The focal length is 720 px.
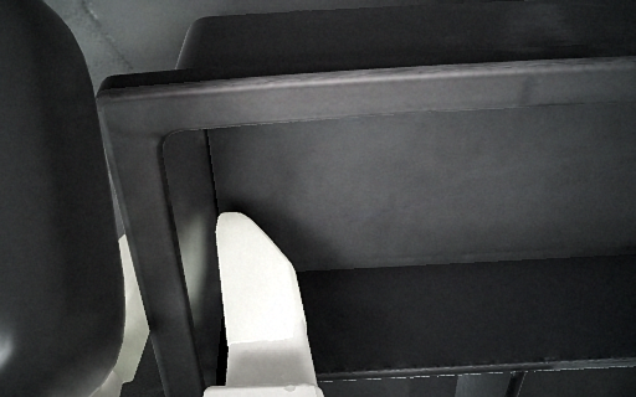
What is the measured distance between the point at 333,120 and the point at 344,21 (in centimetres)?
2.8

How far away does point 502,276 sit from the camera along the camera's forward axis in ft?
0.647

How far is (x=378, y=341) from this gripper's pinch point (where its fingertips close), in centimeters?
4.7

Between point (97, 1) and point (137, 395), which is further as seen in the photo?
point (137, 395)

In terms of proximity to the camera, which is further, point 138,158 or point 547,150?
point 547,150

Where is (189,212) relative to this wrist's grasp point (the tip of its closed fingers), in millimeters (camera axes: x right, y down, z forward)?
(-9, -3, -19)

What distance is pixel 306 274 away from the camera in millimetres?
201

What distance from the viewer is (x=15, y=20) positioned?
5.5 cm

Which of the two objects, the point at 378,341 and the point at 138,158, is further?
the point at 378,341

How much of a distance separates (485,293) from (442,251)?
0.053 ft

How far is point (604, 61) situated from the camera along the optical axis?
0.376ft

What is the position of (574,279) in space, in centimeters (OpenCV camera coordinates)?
(6.9, 2.2, 19.5)

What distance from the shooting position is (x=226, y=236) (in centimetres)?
15.3

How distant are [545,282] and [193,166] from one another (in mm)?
101

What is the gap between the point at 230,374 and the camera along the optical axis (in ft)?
0.399

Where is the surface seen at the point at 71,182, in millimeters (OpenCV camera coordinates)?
(-19, -1, 56)

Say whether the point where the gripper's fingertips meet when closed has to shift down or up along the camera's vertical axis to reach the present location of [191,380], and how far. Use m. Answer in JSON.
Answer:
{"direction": "down", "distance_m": 0.035}

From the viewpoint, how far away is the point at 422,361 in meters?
0.176

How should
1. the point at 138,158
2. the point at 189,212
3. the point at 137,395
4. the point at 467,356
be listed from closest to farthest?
the point at 138,158 < the point at 189,212 < the point at 467,356 < the point at 137,395

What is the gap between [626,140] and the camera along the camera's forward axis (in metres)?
0.177

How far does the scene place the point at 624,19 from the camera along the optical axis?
5.71 inches

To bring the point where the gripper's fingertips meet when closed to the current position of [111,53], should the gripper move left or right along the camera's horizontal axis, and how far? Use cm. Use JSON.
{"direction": "left", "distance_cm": 3.0}

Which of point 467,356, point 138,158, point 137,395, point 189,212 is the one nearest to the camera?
point 138,158

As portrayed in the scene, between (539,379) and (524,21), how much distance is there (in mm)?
134

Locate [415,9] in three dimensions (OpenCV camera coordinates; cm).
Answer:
(2.1, -4.0, 15.4)

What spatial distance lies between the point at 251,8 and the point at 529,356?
0.106 m

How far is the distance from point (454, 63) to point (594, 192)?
9.0 centimetres
